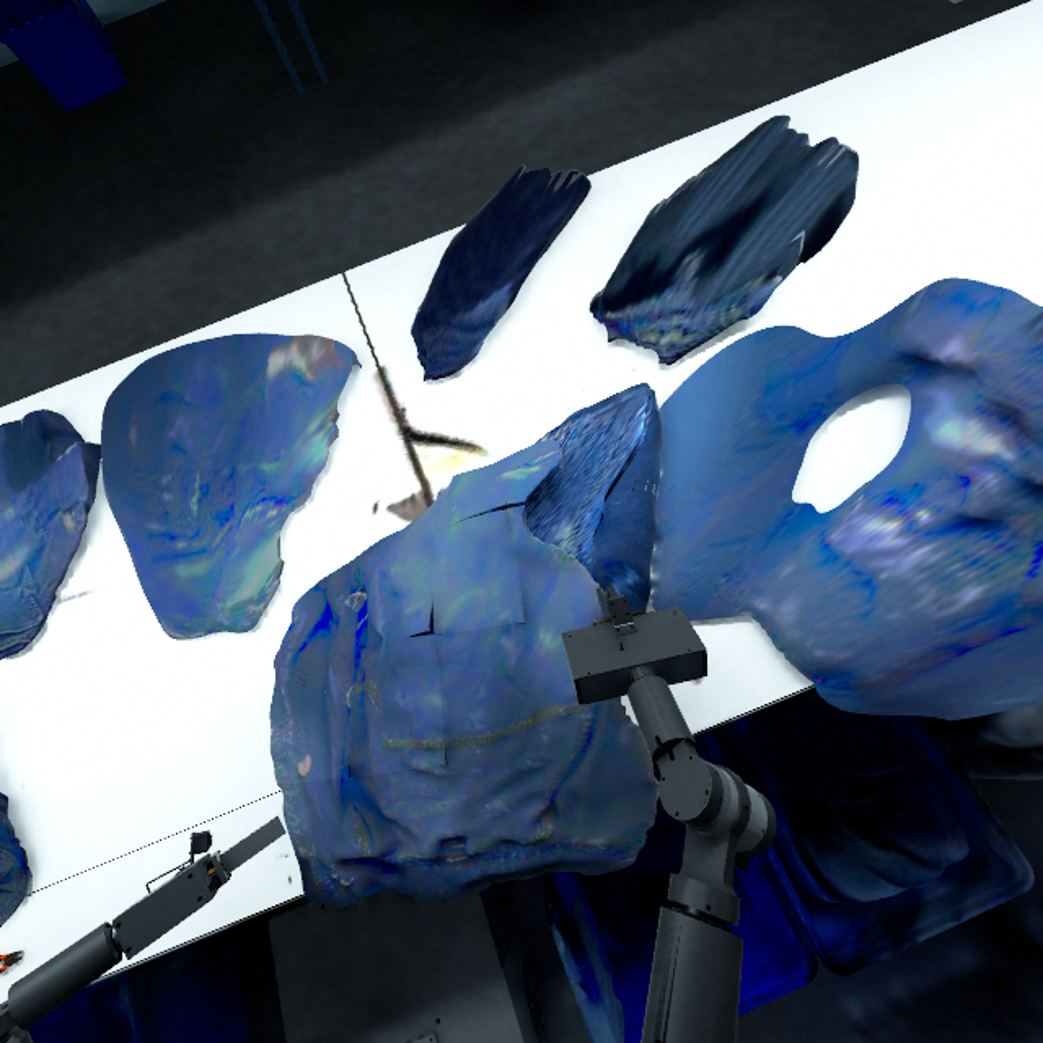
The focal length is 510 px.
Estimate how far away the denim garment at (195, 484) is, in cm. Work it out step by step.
True size ~ 64.1 cm
Endpoints: (149, 602), (256, 332)
Size in the image = sqrt((256 - 149)**2 + (602 - 332)**2) = 290 px
Depth = focal length * true size / size in the image = 510 * 64.1 / 290 = 112.7 cm
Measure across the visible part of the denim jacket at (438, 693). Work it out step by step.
True size ~ 57.2 cm
Endpoints: (392, 534), (494, 883)
Size in the image = sqrt((494 - 392)**2 + (883 - 534)**2) = 364 px
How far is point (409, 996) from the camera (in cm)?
120.8
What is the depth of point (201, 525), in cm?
106.7
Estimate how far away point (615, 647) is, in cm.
61.3
